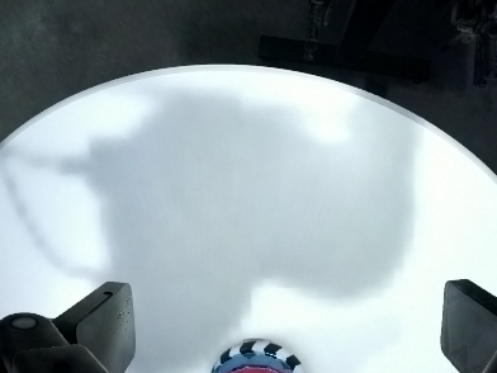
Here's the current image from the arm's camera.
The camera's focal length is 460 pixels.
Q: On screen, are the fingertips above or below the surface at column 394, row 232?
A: below
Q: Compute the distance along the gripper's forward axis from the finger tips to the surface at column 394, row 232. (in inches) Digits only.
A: 13.0
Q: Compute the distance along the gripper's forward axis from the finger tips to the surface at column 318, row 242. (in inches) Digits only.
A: 13.1
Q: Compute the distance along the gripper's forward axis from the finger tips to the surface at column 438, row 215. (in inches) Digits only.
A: 12.9
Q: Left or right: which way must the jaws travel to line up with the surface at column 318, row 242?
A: right
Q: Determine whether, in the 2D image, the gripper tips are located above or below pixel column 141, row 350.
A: above
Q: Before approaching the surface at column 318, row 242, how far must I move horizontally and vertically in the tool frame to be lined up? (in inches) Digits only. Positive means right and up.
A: (+1.8, -1.8)
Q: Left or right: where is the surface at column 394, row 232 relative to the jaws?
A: right
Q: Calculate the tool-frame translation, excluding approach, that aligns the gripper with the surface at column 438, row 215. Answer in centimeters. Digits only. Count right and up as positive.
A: (+17.1, -2.1)
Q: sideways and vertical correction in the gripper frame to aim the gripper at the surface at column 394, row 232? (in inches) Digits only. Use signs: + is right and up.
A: (+4.9, -1.5)
